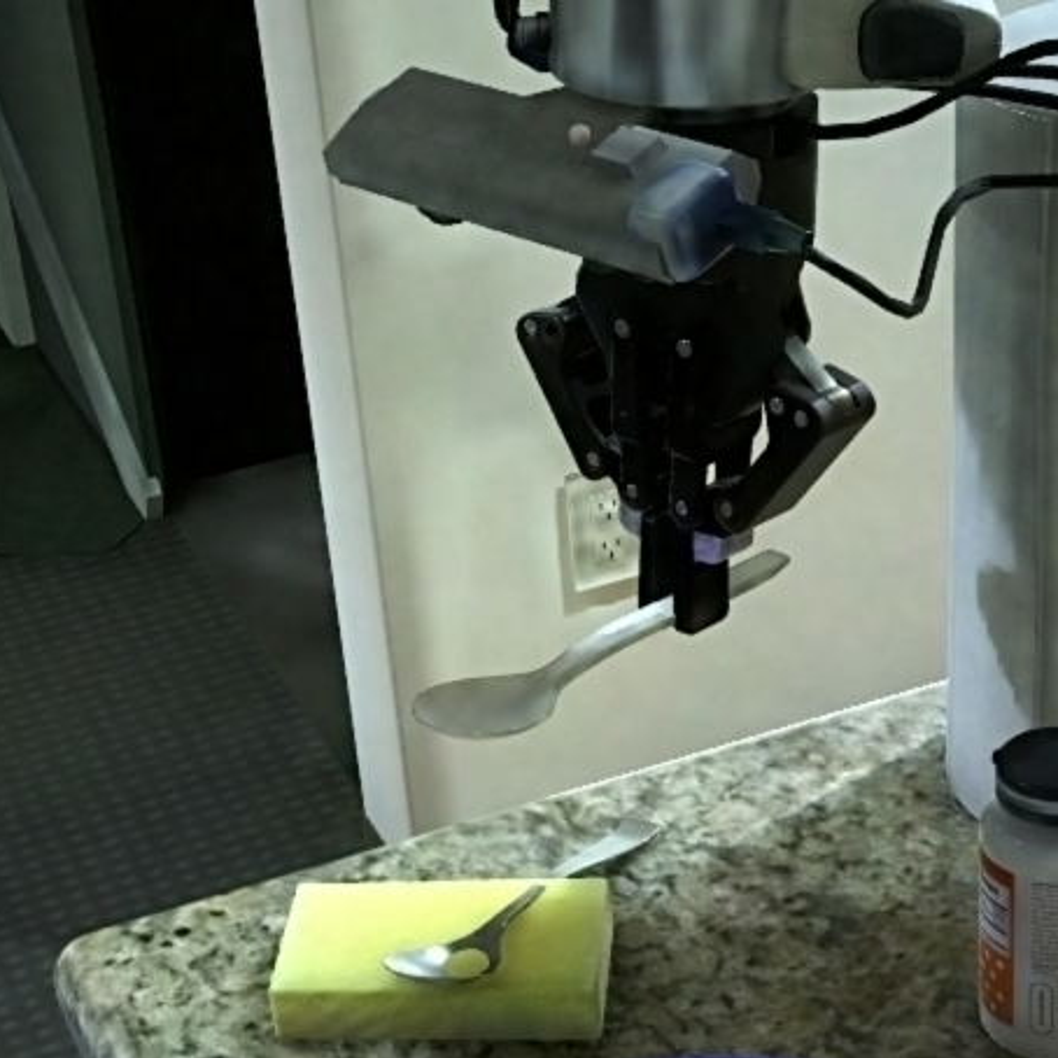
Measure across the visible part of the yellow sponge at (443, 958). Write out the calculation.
Physical size ≈ 11.7 cm
Edge pixels: (277, 958), (609, 958)
Apparent size = 609 - 277 = 332 px
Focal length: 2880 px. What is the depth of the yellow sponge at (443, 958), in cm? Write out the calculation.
Depth = focal length × physical size / apparent size = 2880 × 11.7 / 332 = 101.5 cm
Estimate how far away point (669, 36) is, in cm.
82.1
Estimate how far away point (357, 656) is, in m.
2.596
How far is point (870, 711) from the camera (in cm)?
115.2
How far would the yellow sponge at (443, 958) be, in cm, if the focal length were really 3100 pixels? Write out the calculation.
Depth = focal length × physical size / apparent size = 3100 × 11.7 / 332 = 109.2 cm
